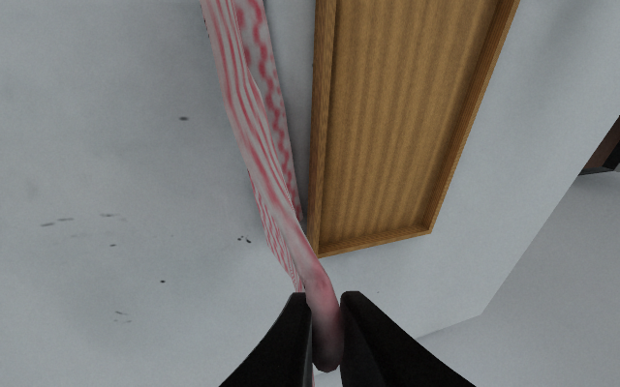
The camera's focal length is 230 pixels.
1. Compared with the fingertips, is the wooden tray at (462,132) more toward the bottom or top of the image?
Top.
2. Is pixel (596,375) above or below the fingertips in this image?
Below.
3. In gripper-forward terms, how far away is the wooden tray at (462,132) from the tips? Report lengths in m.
Around 0.218 metres.
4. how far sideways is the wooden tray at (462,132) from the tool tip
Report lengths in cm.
Right by 18.5 centimetres.
